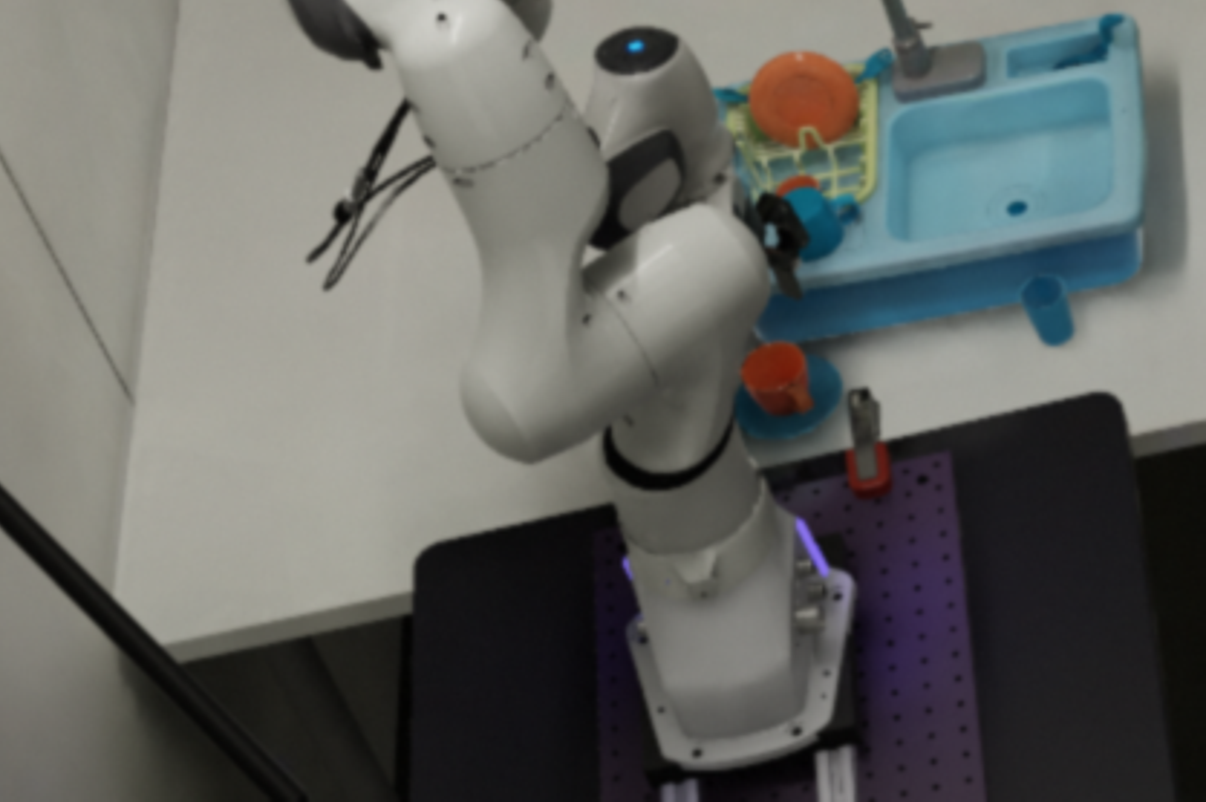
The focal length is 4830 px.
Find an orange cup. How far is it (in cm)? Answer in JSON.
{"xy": [789, 373], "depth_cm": 421.9}
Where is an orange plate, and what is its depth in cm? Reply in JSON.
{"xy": [780, 108], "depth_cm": 432.4}
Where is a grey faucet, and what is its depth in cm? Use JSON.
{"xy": [962, 64], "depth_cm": 427.8}
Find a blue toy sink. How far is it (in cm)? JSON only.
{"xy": [1042, 137], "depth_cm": 428.9}
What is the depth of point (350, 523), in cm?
429.0
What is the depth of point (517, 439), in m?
3.564
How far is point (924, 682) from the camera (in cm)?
376.7
